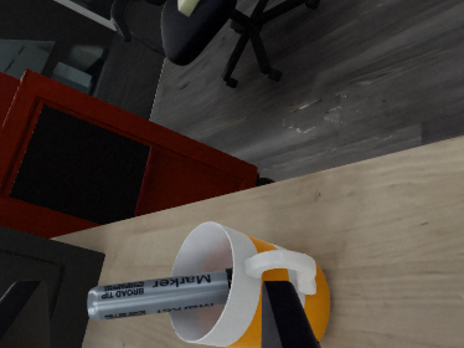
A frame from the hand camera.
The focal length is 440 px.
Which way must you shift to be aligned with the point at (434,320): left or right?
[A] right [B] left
A
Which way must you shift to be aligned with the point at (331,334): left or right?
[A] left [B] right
B
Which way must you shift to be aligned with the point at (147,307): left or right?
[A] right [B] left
B
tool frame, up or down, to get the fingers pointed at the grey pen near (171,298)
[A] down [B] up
A
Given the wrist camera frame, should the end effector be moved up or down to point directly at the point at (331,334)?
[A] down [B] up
A
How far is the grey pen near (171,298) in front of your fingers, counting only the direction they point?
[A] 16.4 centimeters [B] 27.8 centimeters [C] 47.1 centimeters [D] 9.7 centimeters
A
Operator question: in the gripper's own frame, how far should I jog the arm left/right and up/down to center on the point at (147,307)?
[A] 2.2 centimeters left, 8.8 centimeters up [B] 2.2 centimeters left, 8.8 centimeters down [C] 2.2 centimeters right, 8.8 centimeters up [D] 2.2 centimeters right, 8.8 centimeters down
B
